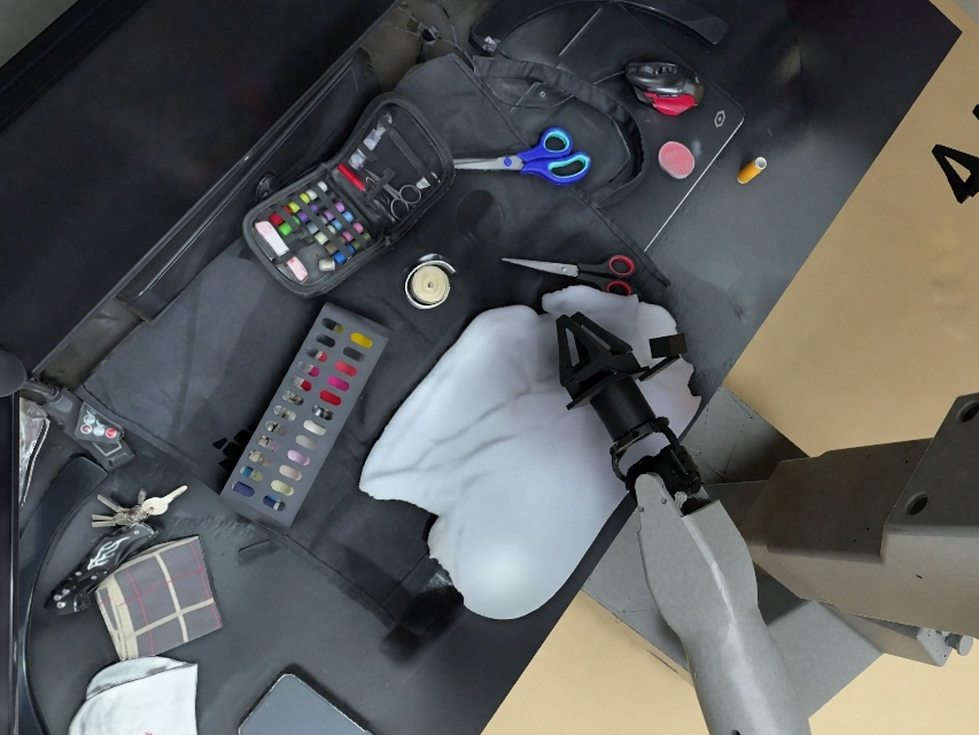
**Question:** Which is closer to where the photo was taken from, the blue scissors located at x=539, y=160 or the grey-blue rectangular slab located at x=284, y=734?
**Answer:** That's the grey-blue rectangular slab.

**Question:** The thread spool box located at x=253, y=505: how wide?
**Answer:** 3.1 inches

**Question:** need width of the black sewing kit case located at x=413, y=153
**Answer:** Around 5.1 inches across.

